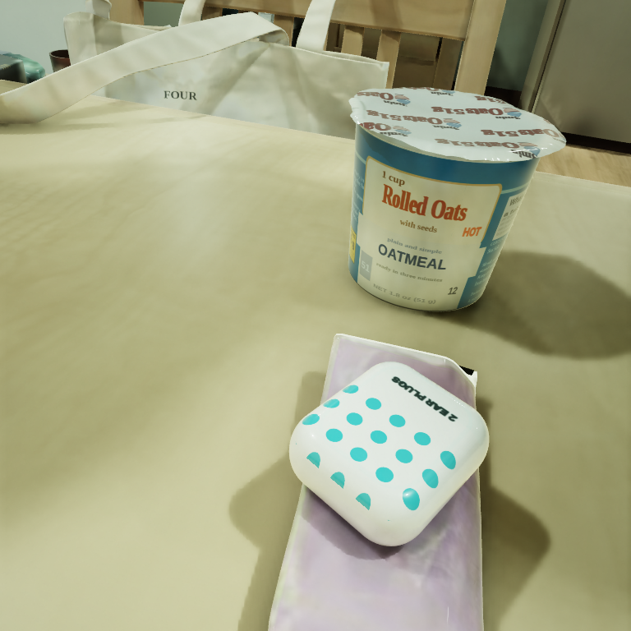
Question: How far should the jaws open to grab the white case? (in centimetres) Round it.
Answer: 4 centimeters

